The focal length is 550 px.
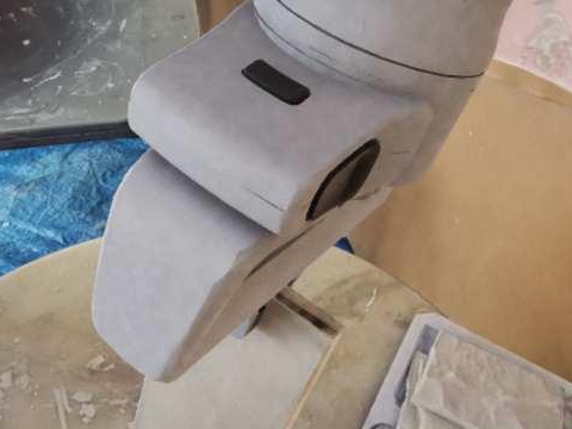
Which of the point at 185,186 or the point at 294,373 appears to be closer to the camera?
the point at 185,186

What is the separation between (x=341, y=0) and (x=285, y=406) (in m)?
0.220

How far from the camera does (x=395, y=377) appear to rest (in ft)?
2.058

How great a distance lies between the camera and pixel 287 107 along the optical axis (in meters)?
0.159

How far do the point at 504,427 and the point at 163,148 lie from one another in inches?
21.20

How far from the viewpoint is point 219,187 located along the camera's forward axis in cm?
15.3

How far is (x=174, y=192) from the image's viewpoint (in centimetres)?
16.7

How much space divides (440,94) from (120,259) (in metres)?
0.115

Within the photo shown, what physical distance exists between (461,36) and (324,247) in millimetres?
126

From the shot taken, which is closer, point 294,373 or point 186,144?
point 186,144

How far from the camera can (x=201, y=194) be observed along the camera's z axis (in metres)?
0.167

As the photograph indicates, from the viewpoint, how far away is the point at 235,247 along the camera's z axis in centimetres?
15.8

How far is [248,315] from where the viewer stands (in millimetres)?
220

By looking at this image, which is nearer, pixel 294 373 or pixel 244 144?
pixel 244 144

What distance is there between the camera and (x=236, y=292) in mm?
193

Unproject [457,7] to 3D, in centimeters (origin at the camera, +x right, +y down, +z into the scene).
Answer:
(5.0, -6.1, 16.1)

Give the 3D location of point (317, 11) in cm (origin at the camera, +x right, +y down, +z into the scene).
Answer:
(1.0, -6.1, 16.6)
